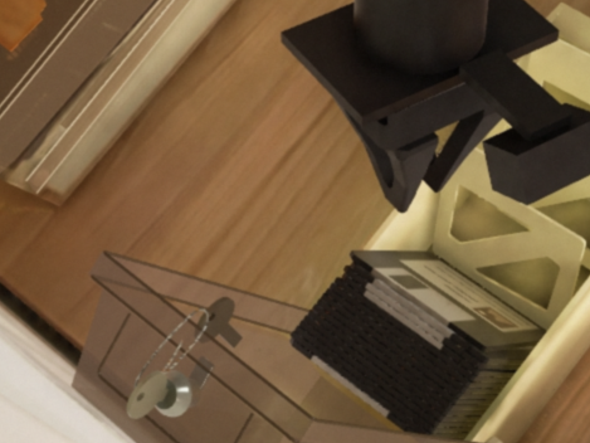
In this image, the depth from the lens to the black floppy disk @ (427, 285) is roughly 82 cm.
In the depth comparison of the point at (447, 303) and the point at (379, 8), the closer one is the point at (379, 8).
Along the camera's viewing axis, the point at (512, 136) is 62 cm out.
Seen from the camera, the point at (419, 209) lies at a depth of 86 cm.
